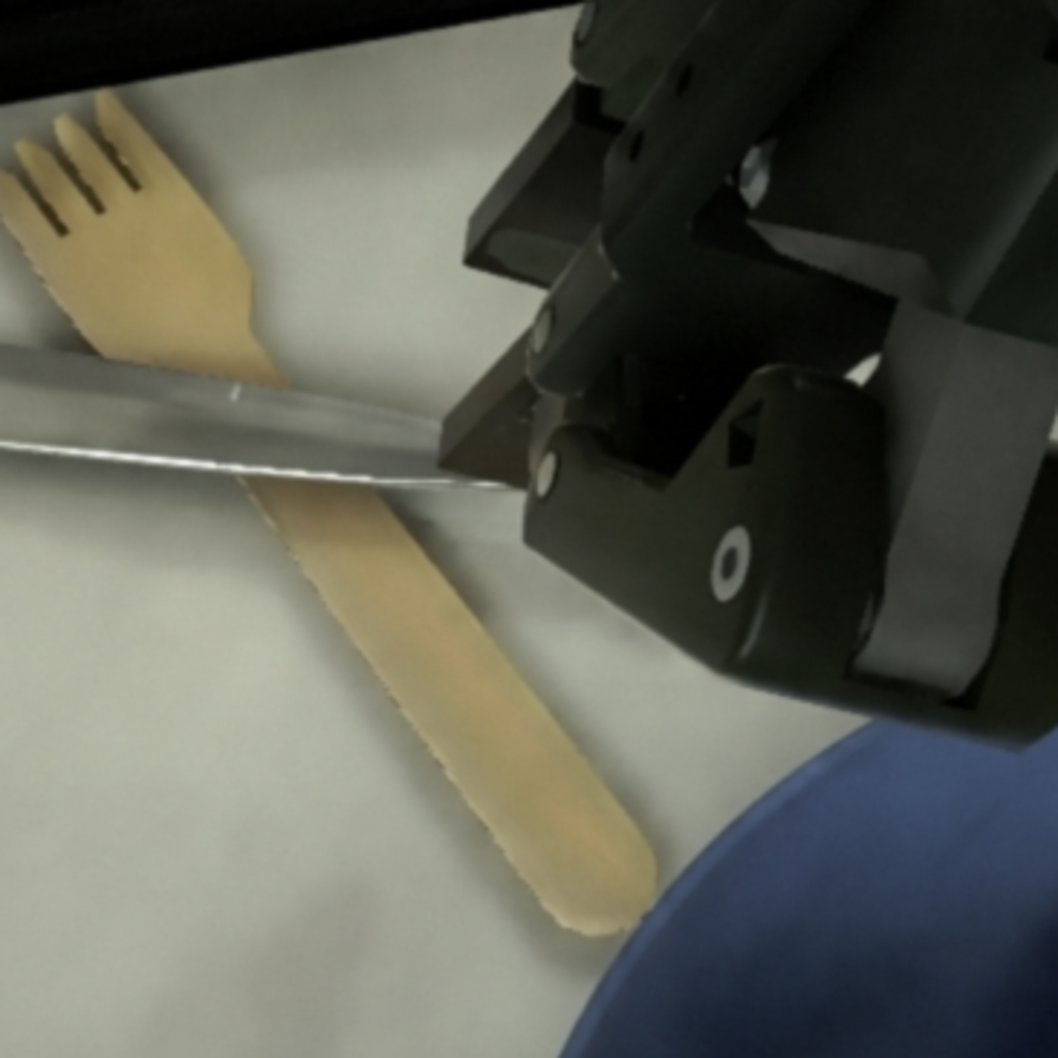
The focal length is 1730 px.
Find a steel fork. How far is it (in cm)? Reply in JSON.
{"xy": [209, 426], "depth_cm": 26.2}
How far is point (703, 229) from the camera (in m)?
0.15
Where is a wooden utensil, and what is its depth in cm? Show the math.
Pixel: (547, 848)
Opposite edges: (408, 720), (501, 650)
Size in the image = √((501 − 408)² + (720 − 650)²) = 116 px
True size ≈ 1.7 cm
Distance from the camera = focal length × true size / size in the image = 1730 × 1.7 / 116 = 25.4 cm
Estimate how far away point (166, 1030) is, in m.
0.24
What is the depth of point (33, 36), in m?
0.29
